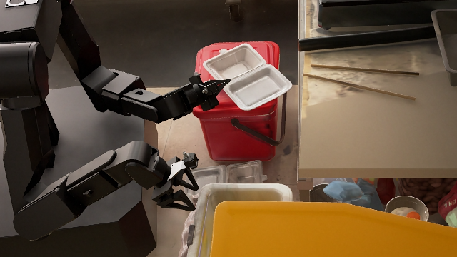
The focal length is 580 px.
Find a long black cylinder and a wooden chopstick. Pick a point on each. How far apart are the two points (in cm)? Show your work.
Long black cylinder: at (352, 40), depth ≈ 132.2 cm
Wooden chopstick: at (408, 72), depth ≈ 124.2 cm
Gap across the image ≈ 13.0 cm
Depth gap = 132.2 − 124.2 = 8.0 cm
Straight-line distance = √(gap across the image² + depth gap²) = √(13.0² + 8.0²) = 15.3 cm
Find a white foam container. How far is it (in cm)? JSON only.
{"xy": [252, 91], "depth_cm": 170.2}
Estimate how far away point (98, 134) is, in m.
1.76
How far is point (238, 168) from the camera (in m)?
1.89
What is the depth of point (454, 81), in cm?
118.5
